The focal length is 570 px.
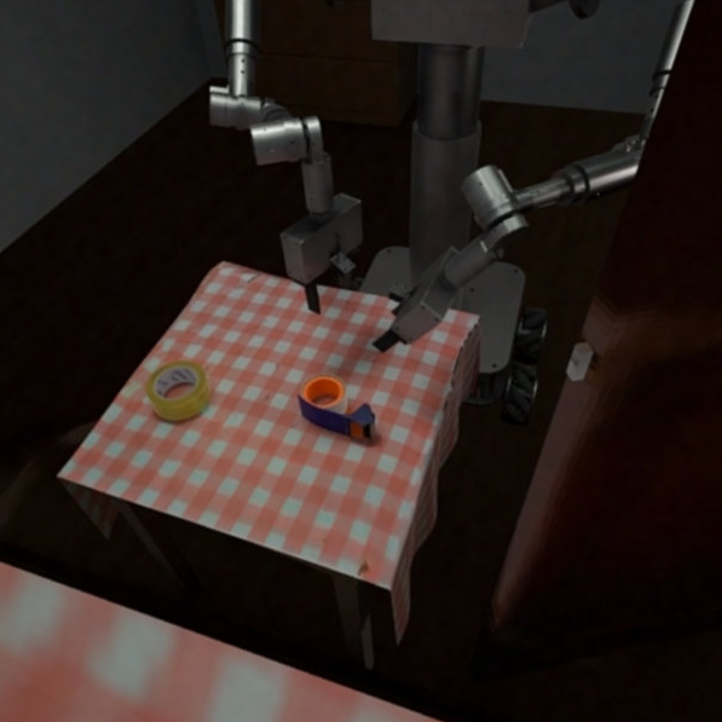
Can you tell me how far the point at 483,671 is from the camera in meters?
1.212

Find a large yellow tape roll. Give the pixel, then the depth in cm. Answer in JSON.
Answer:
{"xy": [177, 374], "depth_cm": 108.5}

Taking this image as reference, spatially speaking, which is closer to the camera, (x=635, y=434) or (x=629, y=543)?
(x=635, y=434)

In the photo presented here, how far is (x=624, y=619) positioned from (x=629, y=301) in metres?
0.920

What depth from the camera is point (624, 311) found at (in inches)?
18.00

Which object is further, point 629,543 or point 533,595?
point 533,595

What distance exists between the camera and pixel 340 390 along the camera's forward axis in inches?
39.88

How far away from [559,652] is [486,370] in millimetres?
683

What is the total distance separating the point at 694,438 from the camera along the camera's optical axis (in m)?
0.632

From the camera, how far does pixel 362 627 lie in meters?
1.049

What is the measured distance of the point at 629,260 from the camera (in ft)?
1.411

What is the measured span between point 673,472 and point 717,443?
61 mm

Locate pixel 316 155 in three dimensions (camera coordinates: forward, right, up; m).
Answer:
(0.837, -0.065, 0.301)

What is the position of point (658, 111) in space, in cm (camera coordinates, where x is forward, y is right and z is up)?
(37.2, 19.2, 16.1)

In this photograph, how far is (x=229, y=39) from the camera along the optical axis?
1102 millimetres

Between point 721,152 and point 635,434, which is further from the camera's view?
point 635,434

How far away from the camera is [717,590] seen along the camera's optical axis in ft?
3.575

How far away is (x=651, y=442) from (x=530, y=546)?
0.234 meters
